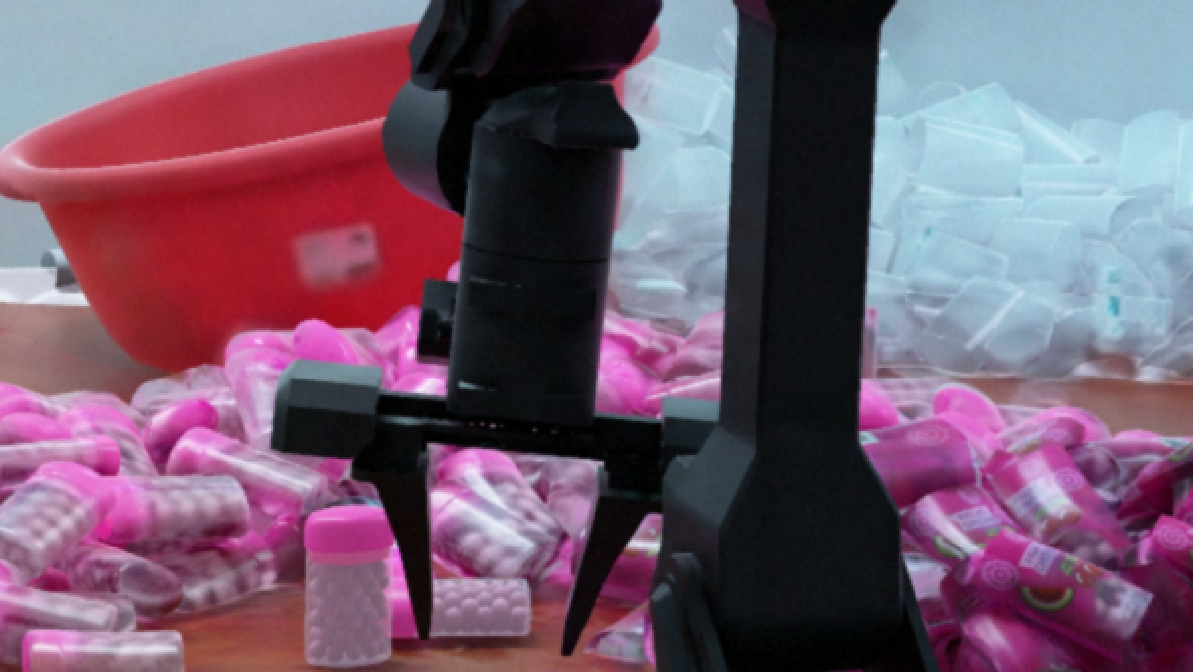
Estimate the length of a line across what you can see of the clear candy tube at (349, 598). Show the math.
Actual size ≈ 6.5 cm
Endpoints: (349, 505), (349, 666)
Apparent size = 666 − 505 = 161 px
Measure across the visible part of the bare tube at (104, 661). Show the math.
Actual size ≈ 6.4 cm
Endpoints: (21, 661), (183, 661)
Apparent size = 183 − 21 = 162 px
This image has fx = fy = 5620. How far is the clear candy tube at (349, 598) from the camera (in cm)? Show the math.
Depth = focal length × actual size / apparent size = 5620 × 6.5 / 161 = 226.9 cm
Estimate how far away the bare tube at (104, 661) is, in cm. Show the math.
Depth = focal length × actual size / apparent size = 5620 × 6.4 / 162 = 222.0 cm
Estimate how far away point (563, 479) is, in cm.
244.2
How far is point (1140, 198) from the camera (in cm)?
284.0
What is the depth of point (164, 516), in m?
2.360
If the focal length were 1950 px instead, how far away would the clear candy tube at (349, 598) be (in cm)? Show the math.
Depth = focal length × actual size / apparent size = 1950 × 6.5 / 161 = 78.7 cm
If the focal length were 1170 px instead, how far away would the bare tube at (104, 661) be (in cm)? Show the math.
Depth = focal length × actual size / apparent size = 1170 × 6.4 / 162 = 46.2 cm
